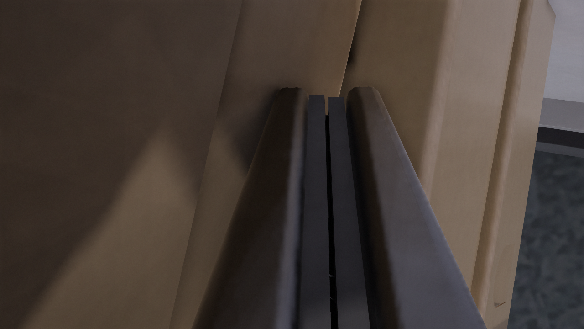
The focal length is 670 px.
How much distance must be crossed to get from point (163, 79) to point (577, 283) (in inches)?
20.85

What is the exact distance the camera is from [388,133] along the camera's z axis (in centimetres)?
7.0

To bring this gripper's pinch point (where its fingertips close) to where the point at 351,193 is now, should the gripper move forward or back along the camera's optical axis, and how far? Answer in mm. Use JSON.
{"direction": "back", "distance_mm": 31}

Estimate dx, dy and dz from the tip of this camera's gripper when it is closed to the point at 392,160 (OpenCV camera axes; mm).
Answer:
(5, -2, -28)

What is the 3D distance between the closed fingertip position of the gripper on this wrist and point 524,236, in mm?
484

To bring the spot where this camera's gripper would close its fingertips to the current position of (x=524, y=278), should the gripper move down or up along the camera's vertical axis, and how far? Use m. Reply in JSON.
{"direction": "down", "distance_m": 0.088}

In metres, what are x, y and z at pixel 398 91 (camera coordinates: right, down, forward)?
(0.018, -0.012, 0.112)

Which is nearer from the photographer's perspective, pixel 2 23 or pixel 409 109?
pixel 2 23

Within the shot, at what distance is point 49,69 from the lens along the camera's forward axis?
43 millimetres

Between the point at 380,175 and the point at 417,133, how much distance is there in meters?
0.052

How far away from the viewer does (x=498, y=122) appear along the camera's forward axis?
0.189 meters

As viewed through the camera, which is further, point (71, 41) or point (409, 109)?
point (409, 109)

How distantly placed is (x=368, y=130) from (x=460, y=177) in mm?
60

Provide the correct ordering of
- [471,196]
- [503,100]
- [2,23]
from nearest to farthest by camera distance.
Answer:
[2,23], [471,196], [503,100]

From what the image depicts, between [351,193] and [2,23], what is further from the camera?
[351,193]

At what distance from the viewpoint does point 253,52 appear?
0.252ft

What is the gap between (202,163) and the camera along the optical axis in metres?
0.061

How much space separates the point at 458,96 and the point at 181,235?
0.231ft

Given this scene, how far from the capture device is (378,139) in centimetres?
6.8

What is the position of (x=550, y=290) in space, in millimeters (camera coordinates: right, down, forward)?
(202, 99, 527)

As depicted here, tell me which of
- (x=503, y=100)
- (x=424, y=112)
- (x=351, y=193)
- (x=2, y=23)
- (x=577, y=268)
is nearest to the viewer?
(x=2, y=23)

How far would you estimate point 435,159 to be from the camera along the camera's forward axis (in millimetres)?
111

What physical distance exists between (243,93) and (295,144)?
0.012 metres

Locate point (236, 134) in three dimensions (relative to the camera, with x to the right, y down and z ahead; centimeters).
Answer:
(-0.6, -0.3, 7.8)

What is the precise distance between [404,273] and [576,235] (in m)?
0.524

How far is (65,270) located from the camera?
0.161 feet

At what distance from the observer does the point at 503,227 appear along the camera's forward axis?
19.8 cm
